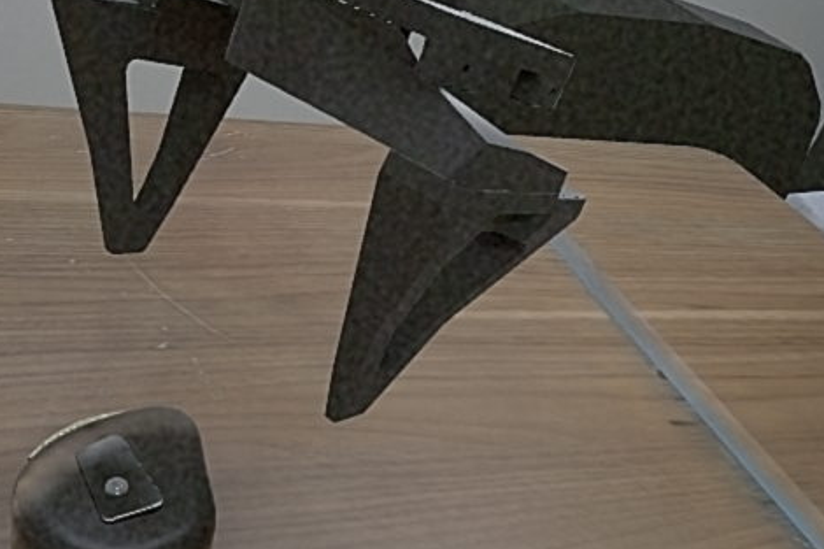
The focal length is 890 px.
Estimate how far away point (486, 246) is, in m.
0.221
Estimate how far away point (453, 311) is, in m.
0.225
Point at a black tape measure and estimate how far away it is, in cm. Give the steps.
Position in the image: (121, 497)
Edges: (10, 544), (215, 504)
Size in pixels = sqrt((215 - 10)**2 + (544 - 504)**2) = 209 px
True size ~ 6.2 cm
Depth = focal length * true size / size in pixels = 890 * 6.2 / 209 = 26.4 cm
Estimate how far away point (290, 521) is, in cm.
32.0
